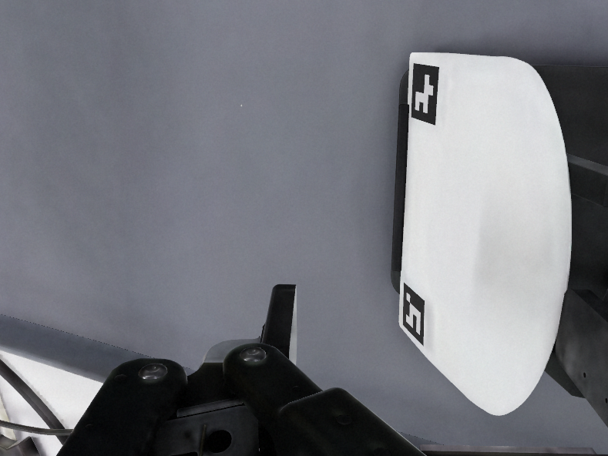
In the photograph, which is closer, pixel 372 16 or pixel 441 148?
pixel 441 148

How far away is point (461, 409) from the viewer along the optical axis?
0.27m

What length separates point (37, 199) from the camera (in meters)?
0.35

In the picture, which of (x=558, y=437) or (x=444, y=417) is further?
(x=444, y=417)

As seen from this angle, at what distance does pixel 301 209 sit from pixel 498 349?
0.12 meters

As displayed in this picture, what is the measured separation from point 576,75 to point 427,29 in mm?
58

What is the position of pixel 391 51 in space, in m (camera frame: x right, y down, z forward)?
(0.036, -0.071, 0.234)

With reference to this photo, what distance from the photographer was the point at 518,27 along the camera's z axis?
212 millimetres

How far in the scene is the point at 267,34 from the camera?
0.26 meters

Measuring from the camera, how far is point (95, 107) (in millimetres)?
310

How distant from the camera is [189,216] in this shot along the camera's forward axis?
12.02 inches

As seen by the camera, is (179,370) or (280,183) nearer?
(179,370)

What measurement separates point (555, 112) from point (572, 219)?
79mm

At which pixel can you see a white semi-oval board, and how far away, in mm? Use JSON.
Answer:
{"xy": [515, 236], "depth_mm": 172}

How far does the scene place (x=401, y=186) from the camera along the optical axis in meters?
0.24

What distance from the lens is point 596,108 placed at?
20.4 centimetres

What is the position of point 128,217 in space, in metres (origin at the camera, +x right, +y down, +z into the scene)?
(-0.097, -0.006, 0.324)

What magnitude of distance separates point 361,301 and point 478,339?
8.5 centimetres
